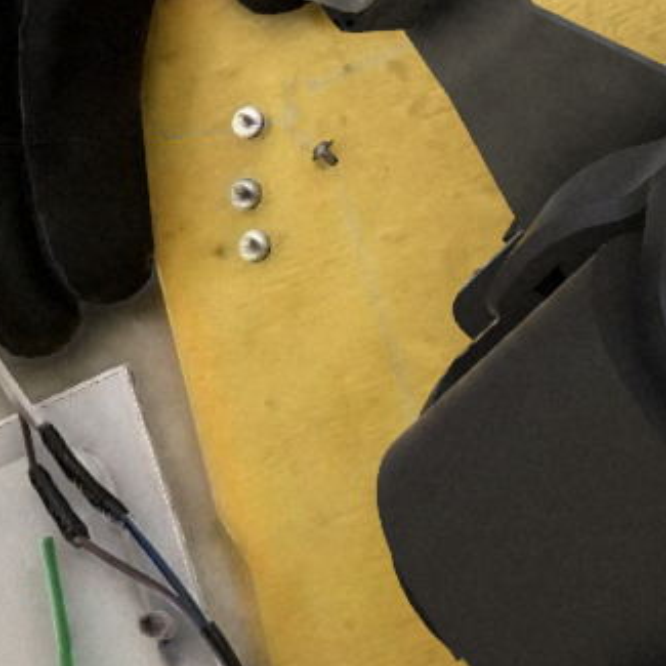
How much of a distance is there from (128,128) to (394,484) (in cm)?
23.9

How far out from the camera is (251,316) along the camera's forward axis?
2.438 feet

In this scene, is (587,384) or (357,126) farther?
(357,126)

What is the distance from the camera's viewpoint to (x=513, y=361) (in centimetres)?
52.2

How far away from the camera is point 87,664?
73.1cm

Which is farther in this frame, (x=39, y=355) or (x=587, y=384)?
(x=39, y=355)

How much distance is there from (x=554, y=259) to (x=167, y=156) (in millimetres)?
217

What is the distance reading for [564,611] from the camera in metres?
0.513

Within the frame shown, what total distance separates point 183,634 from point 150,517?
29 millimetres

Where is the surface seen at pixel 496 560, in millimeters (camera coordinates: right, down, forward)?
(27, 37, 520)

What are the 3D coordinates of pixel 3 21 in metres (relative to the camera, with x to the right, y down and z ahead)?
(-0.081, -0.076, 0.771)

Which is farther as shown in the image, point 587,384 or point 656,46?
point 656,46

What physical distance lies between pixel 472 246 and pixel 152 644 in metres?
0.117

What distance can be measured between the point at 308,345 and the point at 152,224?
0.052 m

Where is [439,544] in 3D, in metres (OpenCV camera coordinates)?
(0.018, 0.035, 0.527)

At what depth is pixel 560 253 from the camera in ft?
1.833

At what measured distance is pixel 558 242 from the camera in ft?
1.830

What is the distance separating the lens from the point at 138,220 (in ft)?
2.467

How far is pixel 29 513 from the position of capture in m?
0.745

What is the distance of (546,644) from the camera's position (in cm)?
51.6

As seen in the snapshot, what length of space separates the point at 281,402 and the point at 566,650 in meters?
0.230
